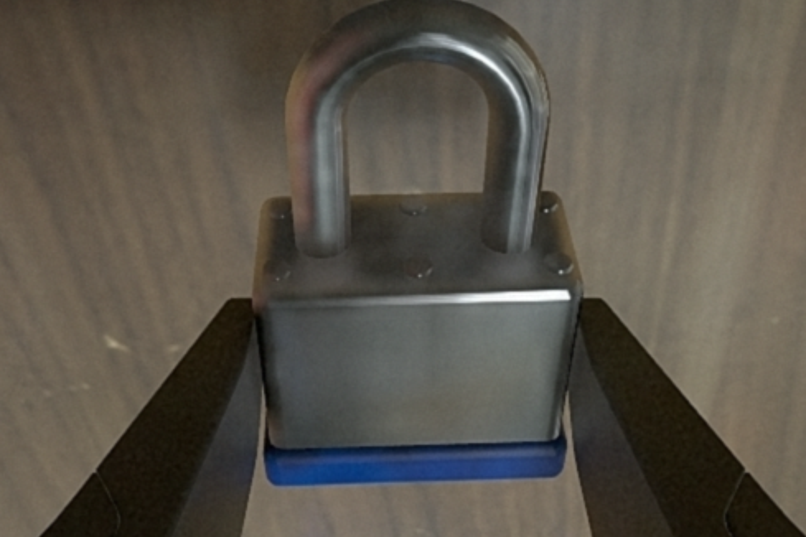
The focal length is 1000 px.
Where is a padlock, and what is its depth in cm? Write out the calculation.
Pixel: (488, 290)
Edge pixels: (257, 244), (570, 234)
Size in pixels = √((570 - 257)² + (244 - 234)²) = 313 px
Actual size ≈ 3.9 cm
Distance = focal length × actual size / size in pixels = 1000 × 3.9 / 313 = 12.5 cm
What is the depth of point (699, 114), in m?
0.179
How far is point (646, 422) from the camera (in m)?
0.110
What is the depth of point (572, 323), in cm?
12.2
